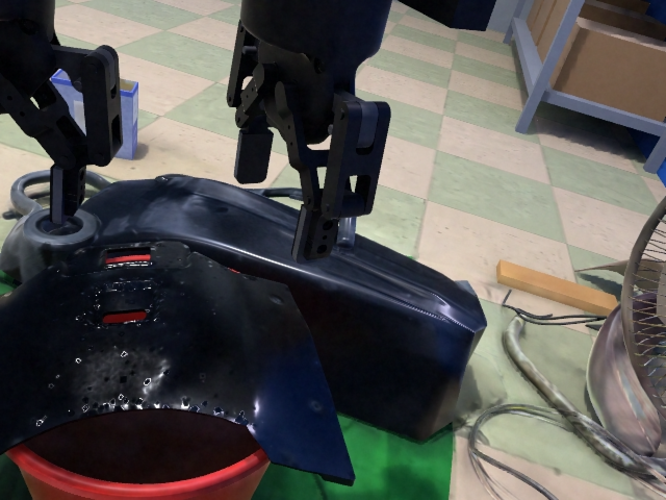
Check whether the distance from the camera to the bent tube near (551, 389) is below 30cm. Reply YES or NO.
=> NO
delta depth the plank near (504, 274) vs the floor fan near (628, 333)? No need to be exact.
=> Approx. 28cm
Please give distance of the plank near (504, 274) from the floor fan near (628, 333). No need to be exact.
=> Approx. 29cm
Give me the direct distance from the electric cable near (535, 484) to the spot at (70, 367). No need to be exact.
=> Approx. 43cm
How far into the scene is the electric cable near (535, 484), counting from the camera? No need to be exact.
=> Approx. 54cm
